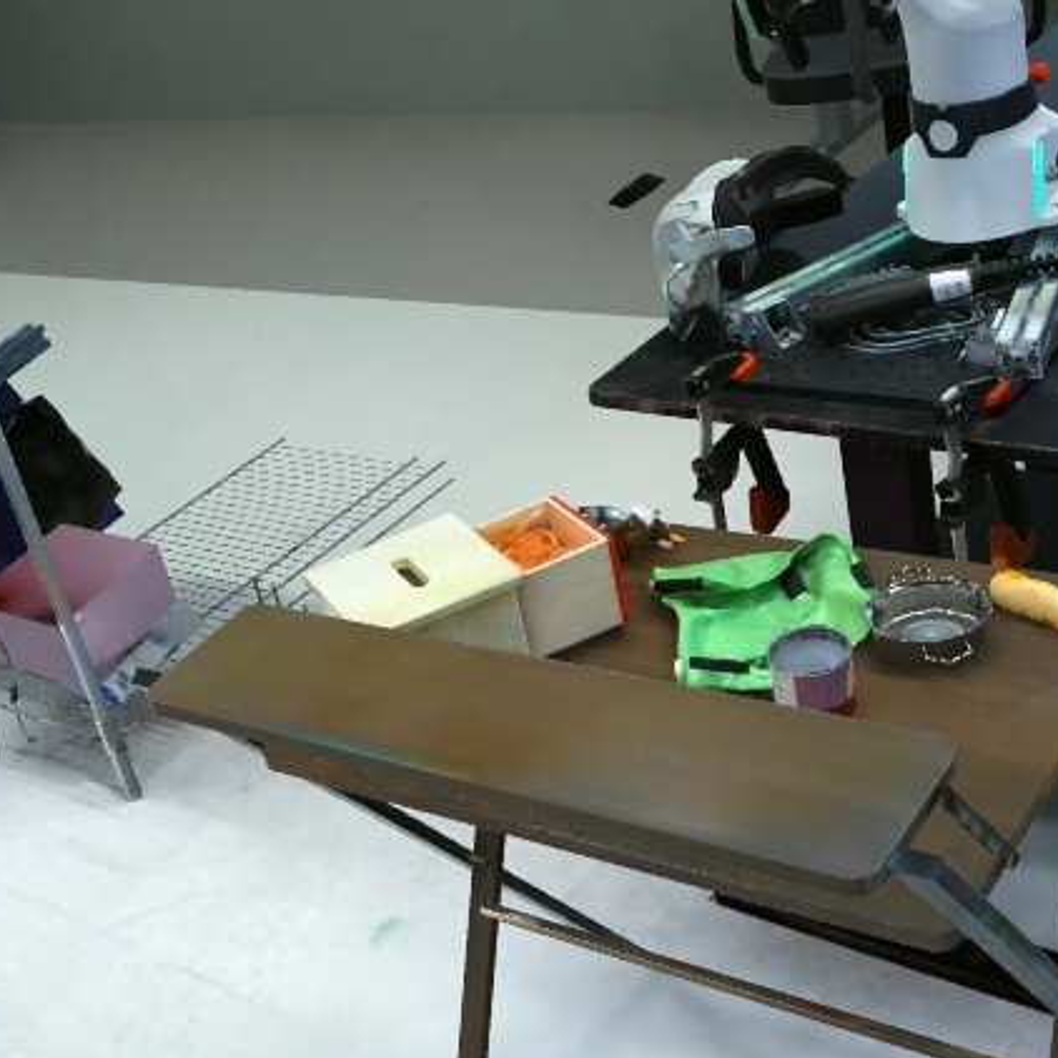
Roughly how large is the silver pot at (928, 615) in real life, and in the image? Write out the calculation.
Physical size ~ 10.0 cm
Opposite edges: (865, 604), (984, 634)
Apparent size = sqrt((984 - 865)**2 + (634 - 604)**2) = 123 px
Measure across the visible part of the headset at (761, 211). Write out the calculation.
Physical size ~ 23.1 cm
Opposite edges: (664, 303), (824, 153)
Apparent size = sqrt((824 - 664)**2 + (303 - 153)**2) = 219 px
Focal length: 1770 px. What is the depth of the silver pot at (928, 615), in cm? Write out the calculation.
Depth = focal length * physical size / apparent size = 1770 * 10.0 / 123 = 143.9 cm
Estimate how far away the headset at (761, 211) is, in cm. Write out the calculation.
Depth = focal length * physical size / apparent size = 1770 * 23.1 / 219 = 186.7 cm
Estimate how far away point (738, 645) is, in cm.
150.5
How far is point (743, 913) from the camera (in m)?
2.271
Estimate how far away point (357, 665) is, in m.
1.393
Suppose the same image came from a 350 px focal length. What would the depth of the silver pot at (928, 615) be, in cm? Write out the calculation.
Depth = focal length * physical size / apparent size = 350 * 10.0 / 123 = 28.5 cm
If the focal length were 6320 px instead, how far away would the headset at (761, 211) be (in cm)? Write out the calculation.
Depth = focal length * physical size / apparent size = 6320 * 23.1 / 219 = 666.6 cm
